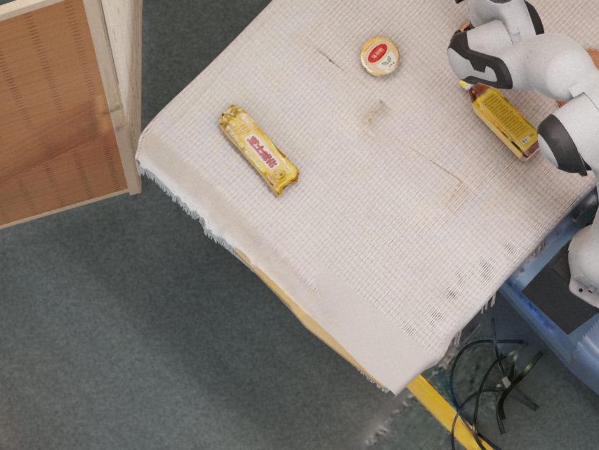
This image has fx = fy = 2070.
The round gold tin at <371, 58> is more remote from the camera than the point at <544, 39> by 1.8 ft.
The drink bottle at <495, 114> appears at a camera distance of 13.6 ft.
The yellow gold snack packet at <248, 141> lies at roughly 13.5 ft from the camera.
